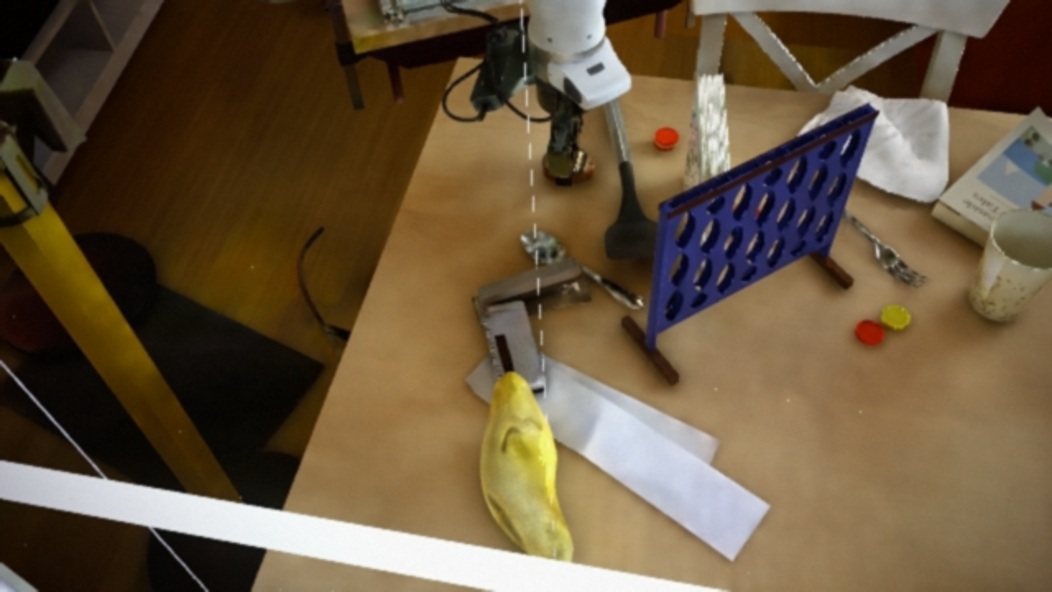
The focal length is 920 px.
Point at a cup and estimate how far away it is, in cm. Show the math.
Location: (1023, 275)
Opposite edges: (1000, 320), (1033, 210)
Size in the image = sqrt((1033 - 1000)^2 + (320 - 210)^2) = 115 px
Real size ≈ 12.9 cm
Depth = focal length * real size / size in the image = 920 * 12.9 / 115 = 103.2 cm
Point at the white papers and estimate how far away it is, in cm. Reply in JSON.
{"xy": [732, 508], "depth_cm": 93.7}
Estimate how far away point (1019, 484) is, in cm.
94.4
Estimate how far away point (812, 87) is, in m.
1.386
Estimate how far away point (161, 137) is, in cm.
241.4
